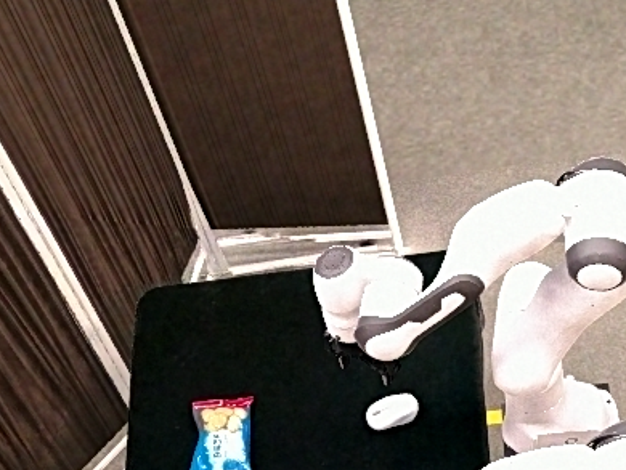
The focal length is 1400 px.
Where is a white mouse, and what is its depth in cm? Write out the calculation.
Location: (400, 413)
Opposite edges: (366, 418), (417, 404)
Size in pixels = √((417 - 366)² + (418 - 404)²) = 53 px
Actual size ≈ 10.5 cm
Depth = focal length × actual size / size in pixels = 1400 × 10.5 / 53 = 277.4 cm
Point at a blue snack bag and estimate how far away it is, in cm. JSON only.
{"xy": [215, 437], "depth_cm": 274.1}
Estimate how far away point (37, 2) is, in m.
2.832
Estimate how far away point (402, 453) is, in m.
2.717
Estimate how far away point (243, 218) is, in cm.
377.9
